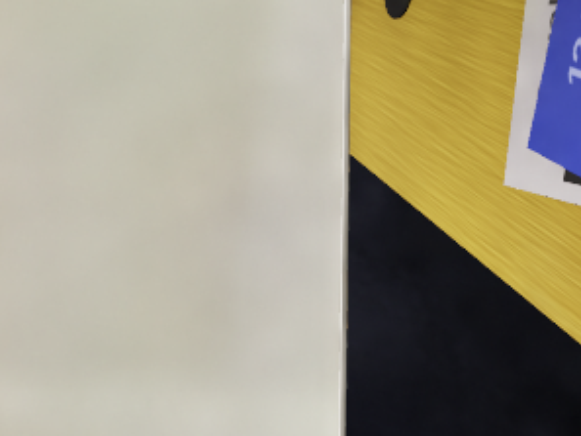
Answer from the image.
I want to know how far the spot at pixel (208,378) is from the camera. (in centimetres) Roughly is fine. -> Approximately 12 cm.
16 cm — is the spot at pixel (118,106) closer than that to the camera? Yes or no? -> yes
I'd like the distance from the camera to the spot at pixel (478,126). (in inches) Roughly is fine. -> The depth is 32 in.
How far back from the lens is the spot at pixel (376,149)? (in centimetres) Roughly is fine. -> Roughly 100 cm from the viewpoint.
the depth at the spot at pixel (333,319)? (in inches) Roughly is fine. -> Approximately 5 in.
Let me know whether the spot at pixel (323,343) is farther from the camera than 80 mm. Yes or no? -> yes
